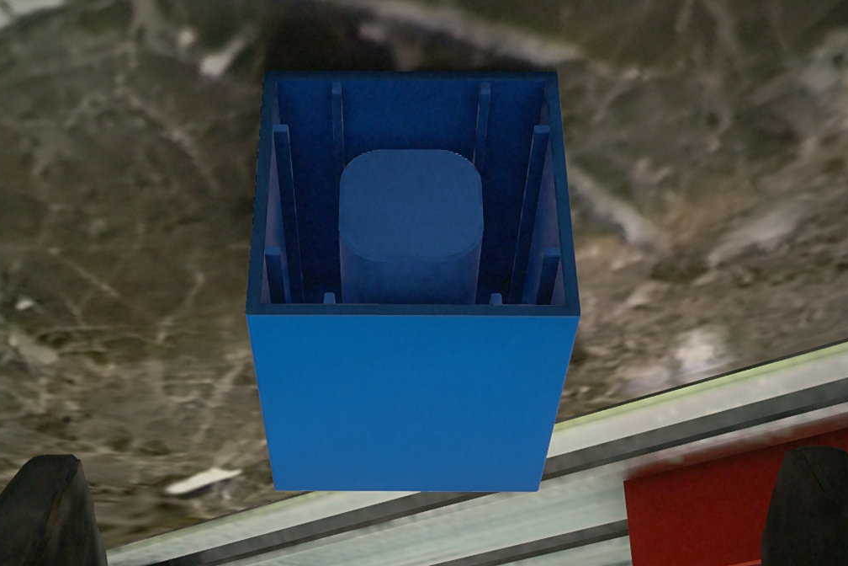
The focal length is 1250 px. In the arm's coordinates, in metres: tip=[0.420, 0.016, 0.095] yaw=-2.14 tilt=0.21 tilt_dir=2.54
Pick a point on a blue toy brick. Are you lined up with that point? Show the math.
Blue toy brick: pixel (426, 227)
Spot straight below the gripper: (425, 48)
Error right in the image ≈ 0.001 m
Error up in the image ≈ -0.007 m
Image right, in the arm's axes = (cos(yaw), sin(yaw)) = (cos(-2.14), sin(-2.14)) = (-0.539, -0.842)
Image up, in the arm's axes = (-sin(yaw), cos(yaw)) = (0.842, -0.539)
Move = error right * image right + error up * image up = 0.001 * (-0.539, -0.842) + (-0.007) * (0.842, -0.539) = (-0.006, 0.003) m
New position = tip + move = (0.420, 0.016) + (-0.006, 0.003) = (0.414, 0.019) m
Distance to move = sqrt((-0.006)^2 + 0.003^2) = 0.007 m
Lined up (within 0.02 m)? 0.007 < 0.02, so yes
